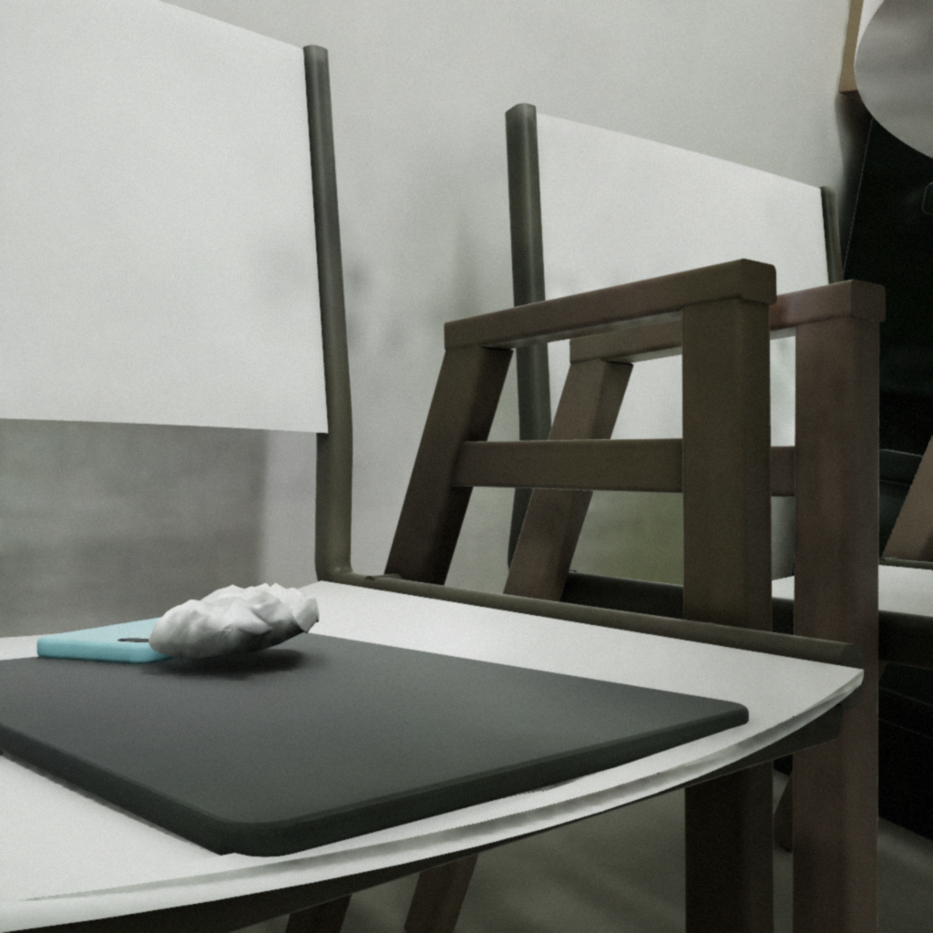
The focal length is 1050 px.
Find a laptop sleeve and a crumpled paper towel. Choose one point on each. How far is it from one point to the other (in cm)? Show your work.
Laptop sleeve: pixel (351, 715), depth ≈ 38.5 cm
Crumpled paper towel: pixel (233, 614), depth ≈ 45.1 cm
Gap in the image plane ≈ 6.4 cm
Depth gap = 45.1 − 38.5 = 6.6 cm
Distance = √(gap in the image plane² + depth gap²) = √(6.4² + 6.6²) = 9.2 cm
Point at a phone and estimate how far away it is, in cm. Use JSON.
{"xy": [109, 650], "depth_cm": 50.4}
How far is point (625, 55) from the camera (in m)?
1.160
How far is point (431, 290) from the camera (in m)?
1.044
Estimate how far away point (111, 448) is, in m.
0.861
